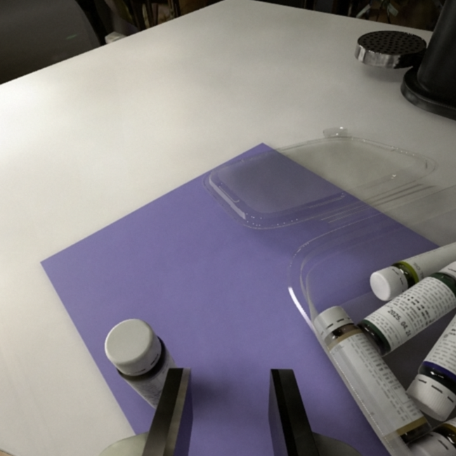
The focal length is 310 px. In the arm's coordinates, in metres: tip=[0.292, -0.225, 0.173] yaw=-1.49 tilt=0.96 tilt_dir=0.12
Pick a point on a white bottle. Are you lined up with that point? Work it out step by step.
White bottle: at (442, 364)
Going straight down, the gripper lands at: (238, 435)
Offset right in the image: about 0.110 m
Offset up in the image: about 0.029 m
Image right, in the arm's axes = (cos(yaw), sin(yaw)) = (cos(-1.49), sin(-1.49)) = (0.081, -0.997)
Image up, in the arm's axes = (-sin(yaw), cos(yaw)) = (0.997, 0.081)
Move = offset right * image right + offset up * image up = 0.110 * (0.081, -0.997) + 0.029 * (0.997, 0.081) = (0.038, -0.107) m
Goal = tip + move = (0.292, -0.225) + (0.038, -0.107) = (0.330, -0.332) m
Length of the move = sqrt(0.038^2 + (-0.107)^2) = 0.114 m
Lined up (within 0.02 m)? 0.114 >= 0.02, so no
